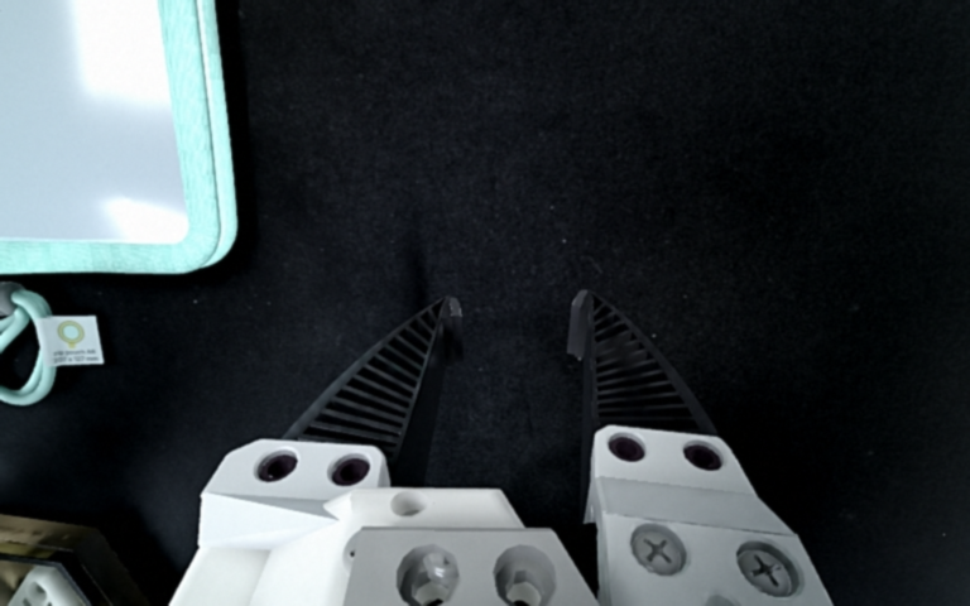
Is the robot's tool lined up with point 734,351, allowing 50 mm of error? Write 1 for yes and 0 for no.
0
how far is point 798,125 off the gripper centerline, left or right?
114 mm to the right
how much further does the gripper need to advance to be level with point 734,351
around 67 mm
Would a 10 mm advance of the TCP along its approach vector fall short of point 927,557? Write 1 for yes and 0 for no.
1
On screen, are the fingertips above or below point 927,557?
above
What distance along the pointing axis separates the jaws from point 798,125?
around 101 mm
